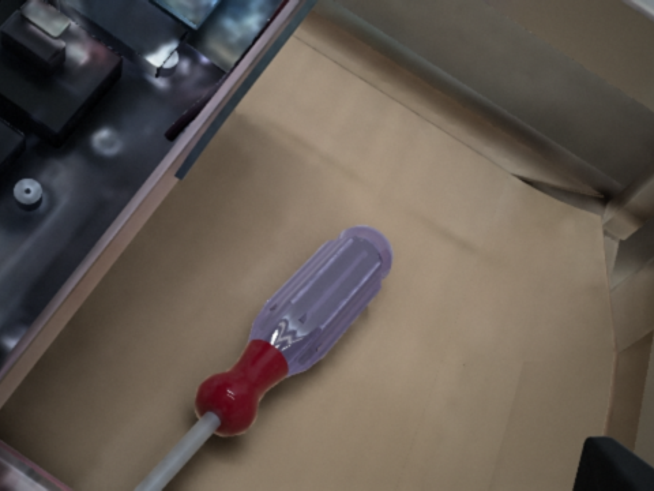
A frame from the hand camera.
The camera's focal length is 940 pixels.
I'm trying to tell which is farther from the camera, the spot at (258, 18) or the spot at (293, 87).
Answer: the spot at (293, 87)
Compare the spot at (161, 325) with the spot at (606, 60): which one is closer to the camera?
Answer: the spot at (161, 325)
the depth at the spot at (128, 190)? Use centimeters.
Answer: 21.8 centimetres
Can you tell how far the spot at (466, 124) is from the camera? Use centimeters.
Answer: 40.4 centimetres
What's the z-distance of the spot at (12, 435) from the camera? Use centimeters.
Answer: 25.7 centimetres
Please estimate how far the spot at (12, 435) lies from the spot at (606, 60). Use centimeters.
Answer: 24.6 centimetres
Distance of the spot at (128, 190) relative to the spot at (258, 18)? Use centimeters.
Answer: 6.0 centimetres
